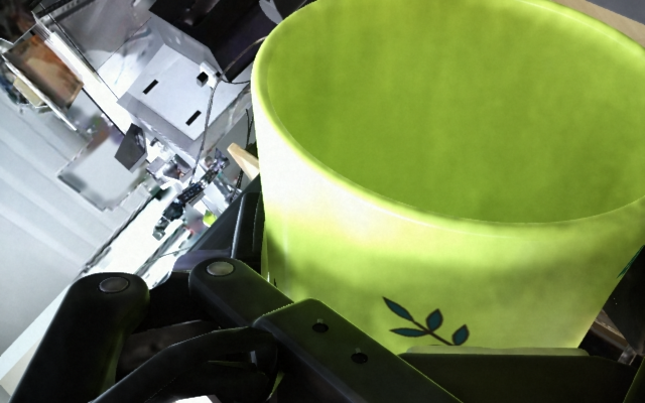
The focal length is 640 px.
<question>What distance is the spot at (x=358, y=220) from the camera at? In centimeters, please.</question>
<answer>10.4</answer>
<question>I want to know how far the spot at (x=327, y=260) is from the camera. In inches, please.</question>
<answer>4.6</answer>
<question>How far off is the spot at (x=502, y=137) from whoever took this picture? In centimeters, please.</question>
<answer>17.8</answer>
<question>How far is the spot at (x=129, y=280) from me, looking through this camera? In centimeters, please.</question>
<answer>11.6</answer>
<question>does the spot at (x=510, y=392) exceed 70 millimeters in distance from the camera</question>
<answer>Yes.</answer>
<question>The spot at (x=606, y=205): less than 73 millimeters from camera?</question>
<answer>No.</answer>
